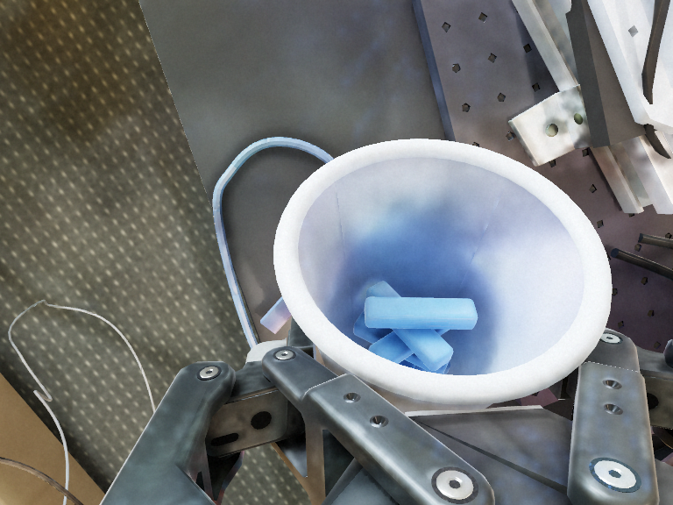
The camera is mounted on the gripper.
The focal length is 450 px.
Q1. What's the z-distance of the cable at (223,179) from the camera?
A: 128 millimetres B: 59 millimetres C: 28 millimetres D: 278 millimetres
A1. D: 278 millimetres

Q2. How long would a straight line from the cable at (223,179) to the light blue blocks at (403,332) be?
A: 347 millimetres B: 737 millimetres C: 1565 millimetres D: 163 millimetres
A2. D: 163 millimetres

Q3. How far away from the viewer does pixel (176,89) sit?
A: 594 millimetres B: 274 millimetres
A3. B: 274 millimetres

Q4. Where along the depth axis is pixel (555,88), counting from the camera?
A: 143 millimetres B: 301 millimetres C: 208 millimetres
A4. B: 301 millimetres

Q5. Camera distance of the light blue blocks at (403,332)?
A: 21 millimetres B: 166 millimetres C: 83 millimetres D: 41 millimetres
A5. B: 166 millimetres

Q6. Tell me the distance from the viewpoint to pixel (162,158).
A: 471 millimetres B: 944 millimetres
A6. B: 944 millimetres

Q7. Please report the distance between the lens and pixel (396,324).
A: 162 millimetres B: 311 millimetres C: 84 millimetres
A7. A: 162 millimetres

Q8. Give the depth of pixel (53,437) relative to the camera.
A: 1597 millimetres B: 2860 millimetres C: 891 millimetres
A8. C: 891 millimetres

